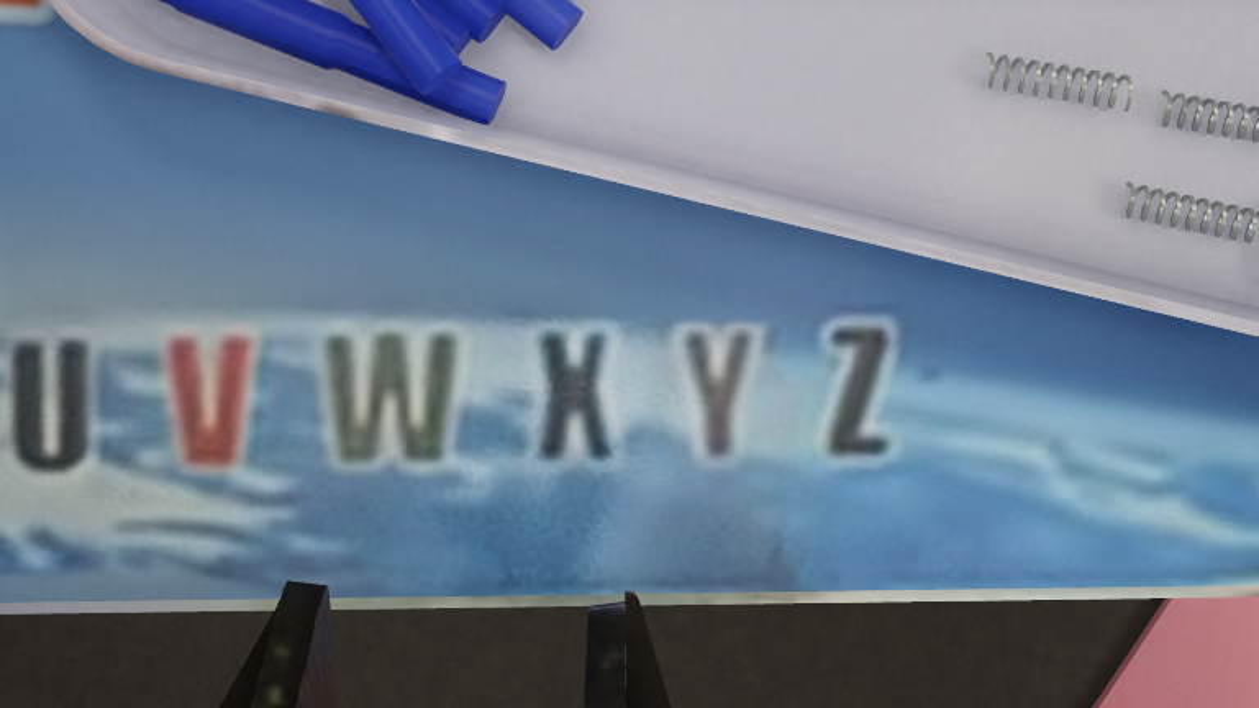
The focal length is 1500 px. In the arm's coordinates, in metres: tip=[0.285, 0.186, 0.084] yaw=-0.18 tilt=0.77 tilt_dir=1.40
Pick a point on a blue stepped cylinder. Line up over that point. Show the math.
Blue stepped cylinder: pixel (402, 28)
Spot straight below the gripper: (543, 490)
Offset right in the image ≈ -0.015 m
Offset up in the image ≈ 0.055 m
Image right, in the arm's axes = (cos(yaw), sin(yaw)) = (cos(-0.18), sin(-0.18)) = (0.984, -0.179)
Image up, in the arm's axes = (-sin(yaw), cos(yaw)) = (0.179, 0.984)
Move = offset right * image right + offset up * image up = -0.015 * (0.984, -0.179) + 0.055 * (0.179, 0.984) = (-0.005, 0.057) m
Target = tip + move = (0.285, 0.186) + (-0.005, 0.057) = (0.280, 0.243) m
Distance to move = sqrt((-0.005)^2 + 0.057^2) = 0.057 m
Lined up before the move (within 0.02 m)? 0.057 >= 0.02, so no
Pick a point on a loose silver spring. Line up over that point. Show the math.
Loose silver spring: pixel (1238, 212)
Spot straight below the gripper: (543, 490)
Offset right in the image ≈ 0.085 m
Offset up in the image ≈ 0.035 m
Image right, in the arm's axes = (cos(yaw), sin(yaw)) = (cos(-0.18), sin(-0.18)) = (0.984, -0.179)
Image up, in the arm's axes = (-sin(yaw), cos(yaw)) = (0.179, 0.984)
Move = offset right * image right + offset up * image up = 0.085 * (0.984, -0.179) + 0.035 * (0.179, 0.984) = (0.090, 0.019) m
Target = tip + move = (0.285, 0.186) + (0.090, 0.019) = (0.375, 0.205) m
Distance to move = sqrt(0.090^2 + 0.019^2) = 0.092 m
Lined up before the move (within 0.02 m)? 0.092 >= 0.02, so no
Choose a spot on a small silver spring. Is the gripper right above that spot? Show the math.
Small silver spring: pixel (1053, 84)
Spot straight below the gripper: (543, 490)
Offset right in the image ≈ 0.063 m
Offset up in the image ≈ 0.050 m
Image right, in the arm's axes = (cos(yaw), sin(yaw)) = (cos(-0.18), sin(-0.18)) = (0.984, -0.179)
Image up, in the arm's axes = (-sin(yaw), cos(yaw)) = (0.179, 0.984)
Move = offset right * image right + offset up * image up = 0.063 * (0.984, -0.179) + 0.050 * (0.179, 0.984) = (0.071, 0.038) m
Target = tip + move = (0.285, 0.186) + (0.071, 0.038) = (0.356, 0.224) m
Distance to move = sqrt(0.071^2 + 0.038^2) = 0.081 m
Lined up (within 0.02 m)? 0.081 >= 0.02, so no
